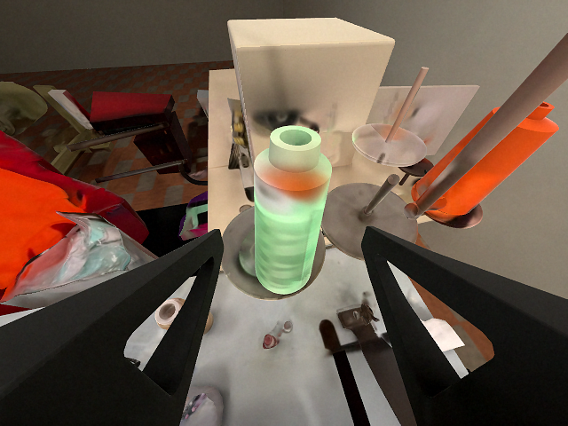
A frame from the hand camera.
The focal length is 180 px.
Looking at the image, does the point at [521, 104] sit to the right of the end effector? yes
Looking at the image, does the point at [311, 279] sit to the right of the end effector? yes
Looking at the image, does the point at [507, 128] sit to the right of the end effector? yes
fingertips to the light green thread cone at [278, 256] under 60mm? yes
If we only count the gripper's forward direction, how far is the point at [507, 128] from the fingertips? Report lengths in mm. Roughly 40mm ahead of the tips.
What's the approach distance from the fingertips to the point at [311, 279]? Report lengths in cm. Estimated 3.6cm.
